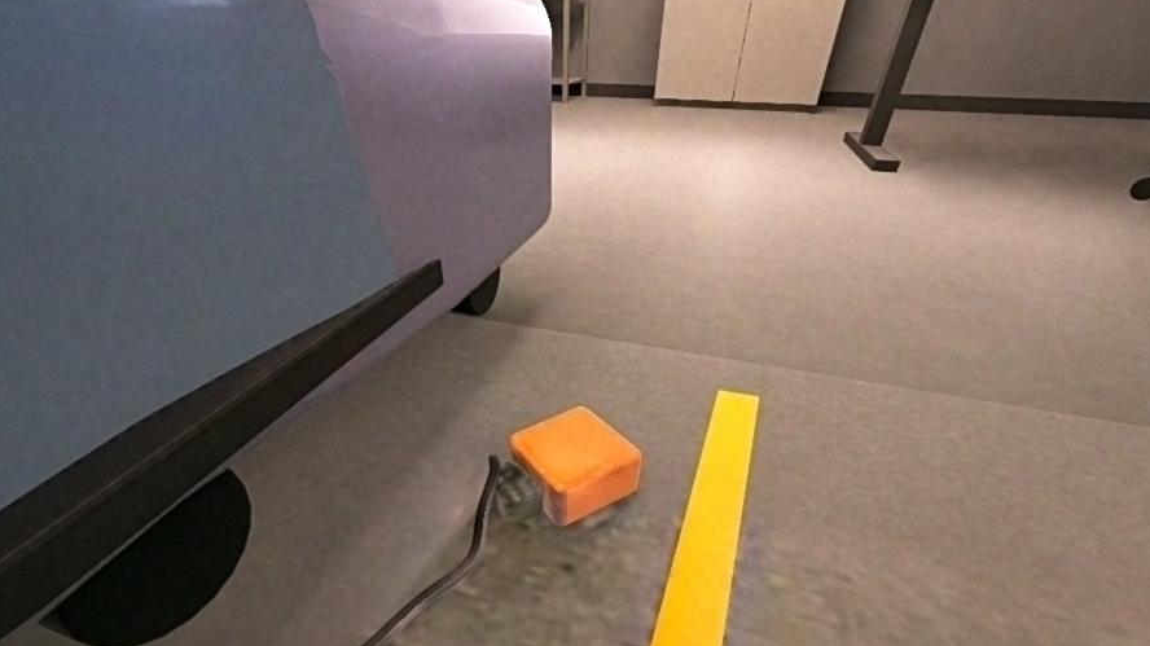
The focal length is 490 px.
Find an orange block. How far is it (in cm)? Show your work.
Position in the image: (557, 449)
Opposite edges: (540, 423), (585, 514)
Apparent size = √((585 − 540)² + (514 − 423)²) = 102 px
Real size ≈ 9.1 cm
Distance from the camera = focal length × real size / apparent size = 490 × 9.1 / 102 = 43.7 cm
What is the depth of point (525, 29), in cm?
50.1
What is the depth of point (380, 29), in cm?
31.2
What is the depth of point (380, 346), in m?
0.39
